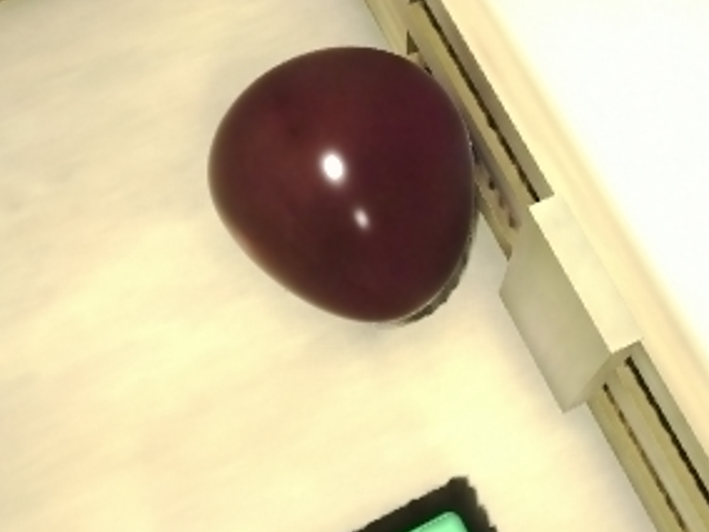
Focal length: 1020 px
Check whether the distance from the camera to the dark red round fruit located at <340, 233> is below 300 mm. Yes
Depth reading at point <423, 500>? Looks like 207 mm.
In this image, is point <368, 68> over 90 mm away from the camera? Yes
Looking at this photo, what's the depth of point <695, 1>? Around 254 mm.
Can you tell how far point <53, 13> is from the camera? Around 248 mm.
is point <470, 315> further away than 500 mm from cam No
